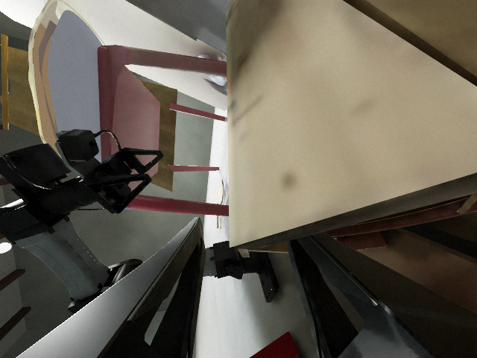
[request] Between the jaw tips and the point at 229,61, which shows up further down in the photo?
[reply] the jaw tips
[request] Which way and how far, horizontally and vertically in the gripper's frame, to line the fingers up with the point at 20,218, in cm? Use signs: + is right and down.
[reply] -37.0, 12.0
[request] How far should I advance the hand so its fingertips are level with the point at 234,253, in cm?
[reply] 20.4
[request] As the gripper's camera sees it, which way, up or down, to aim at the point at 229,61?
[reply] up
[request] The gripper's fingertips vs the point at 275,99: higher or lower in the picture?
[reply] lower
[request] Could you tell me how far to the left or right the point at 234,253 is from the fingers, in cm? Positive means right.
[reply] -0.7
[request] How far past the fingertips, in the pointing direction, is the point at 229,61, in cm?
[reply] 4.5
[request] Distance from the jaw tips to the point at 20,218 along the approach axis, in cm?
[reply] 14.0
